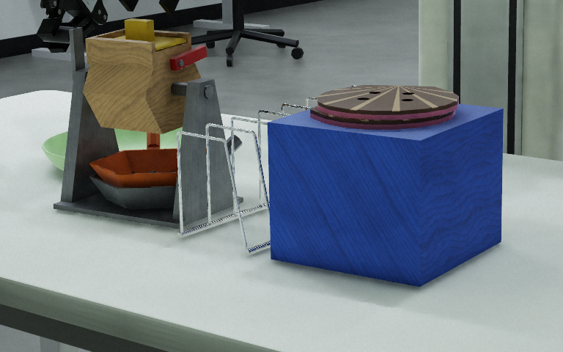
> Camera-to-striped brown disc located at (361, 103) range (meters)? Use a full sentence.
The striped brown disc located at (361, 103) appears at a camera distance of 1.126 meters.
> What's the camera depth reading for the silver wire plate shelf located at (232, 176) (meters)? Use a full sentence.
In camera coordinates, the silver wire plate shelf located at (232, 176) has a depth of 1.163 meters.
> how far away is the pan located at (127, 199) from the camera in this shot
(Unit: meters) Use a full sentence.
The range from the camera to the pan located at (127, 199) is 1.293 meters.
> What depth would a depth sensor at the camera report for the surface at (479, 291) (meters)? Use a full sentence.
The image puts the surface at (479, 291) at a depth of 1.074 meters.
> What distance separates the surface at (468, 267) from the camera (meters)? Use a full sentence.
Measured from the camera, the surface at (468, 267) is 1.133 meters away.
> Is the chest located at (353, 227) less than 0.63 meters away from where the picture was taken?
no
